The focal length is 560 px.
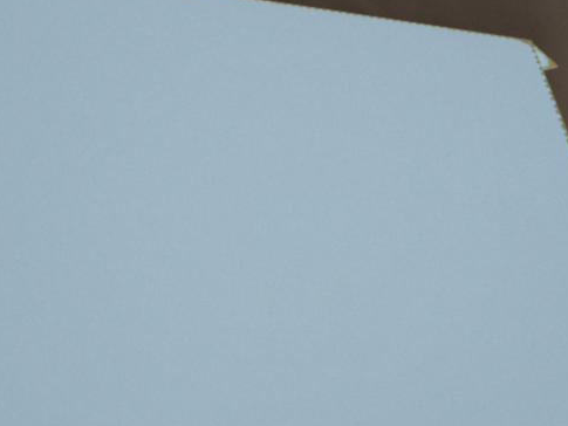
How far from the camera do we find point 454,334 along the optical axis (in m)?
0.060

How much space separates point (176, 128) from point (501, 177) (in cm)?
4.6

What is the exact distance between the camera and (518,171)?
79mm

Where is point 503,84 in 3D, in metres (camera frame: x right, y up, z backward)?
(0.037, 0.021, -0.093)

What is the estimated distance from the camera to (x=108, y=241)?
64 millimetres

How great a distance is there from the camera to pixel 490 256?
0.068 m

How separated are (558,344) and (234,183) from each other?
0.141 feet

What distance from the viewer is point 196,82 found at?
0.280 feet

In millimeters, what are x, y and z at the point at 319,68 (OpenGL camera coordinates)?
(6, 23, -91)

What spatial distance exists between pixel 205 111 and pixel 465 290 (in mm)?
44

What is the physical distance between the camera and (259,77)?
88 millimetres

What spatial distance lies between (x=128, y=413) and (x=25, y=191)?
32 mm

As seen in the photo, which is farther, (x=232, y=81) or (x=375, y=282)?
(x=232, y=81)

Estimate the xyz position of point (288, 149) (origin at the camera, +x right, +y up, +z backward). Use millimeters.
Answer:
(1, 9, -77)

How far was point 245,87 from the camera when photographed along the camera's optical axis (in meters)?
0.086

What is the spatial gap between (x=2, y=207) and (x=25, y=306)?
1.5 cm

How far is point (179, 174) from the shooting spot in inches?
2.84

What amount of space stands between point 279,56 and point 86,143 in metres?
0.035

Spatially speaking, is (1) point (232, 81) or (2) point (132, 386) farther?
(1) point (232, 81)

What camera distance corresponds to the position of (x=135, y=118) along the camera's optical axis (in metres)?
0.078
